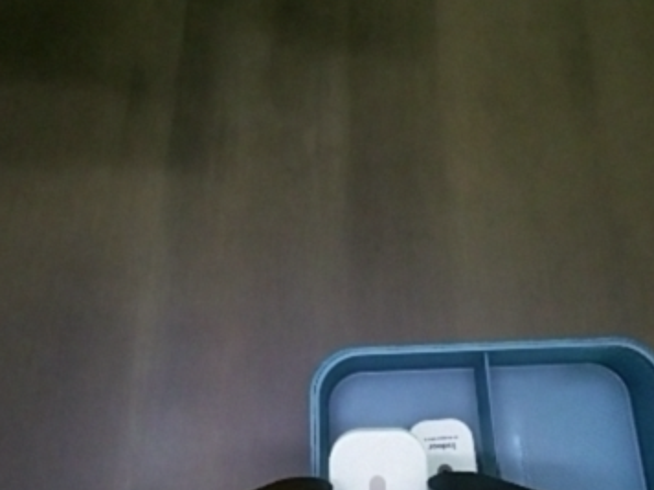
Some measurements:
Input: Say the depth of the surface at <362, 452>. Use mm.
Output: 147 millimetres
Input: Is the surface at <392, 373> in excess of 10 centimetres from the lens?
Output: yes
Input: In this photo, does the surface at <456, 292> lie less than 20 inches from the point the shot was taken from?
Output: yes
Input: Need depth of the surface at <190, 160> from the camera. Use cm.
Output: 43.6 centimetres
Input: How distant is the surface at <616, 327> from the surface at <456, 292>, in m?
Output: 0.118 metres
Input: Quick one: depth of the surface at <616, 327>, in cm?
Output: 34.7 centimetres
